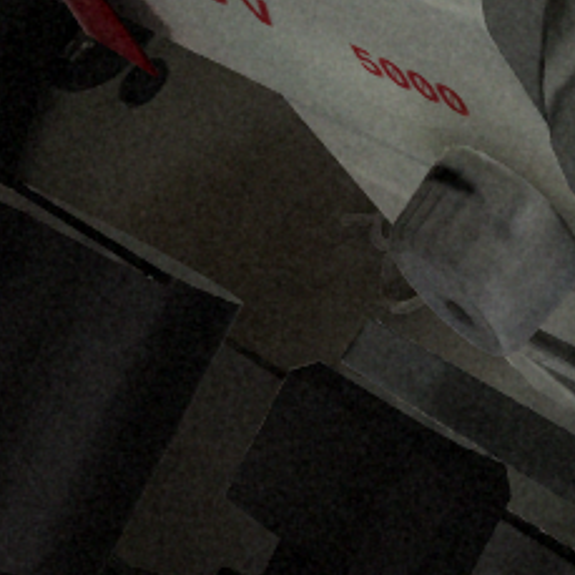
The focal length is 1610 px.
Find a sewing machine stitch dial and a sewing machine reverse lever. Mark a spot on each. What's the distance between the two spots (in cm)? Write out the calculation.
Sewing machine stitch dial: pixel (473, 252), depth ≈ 32.6 cm
Sewing machine reverse lever: pixel (553, 463), depth ≈ 38.7 cm
Difference in the image plane ≈ 5.9 cm
Depth difference = 38.7 - 32.6 = 6.1 cm
Total distance = √(difference in the image plane² + depth difference²) = √(5.9² + 6.1²) = 8.5 cm
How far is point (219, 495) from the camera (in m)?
0.549
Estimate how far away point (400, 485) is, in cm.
34.8
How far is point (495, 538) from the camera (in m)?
0.481
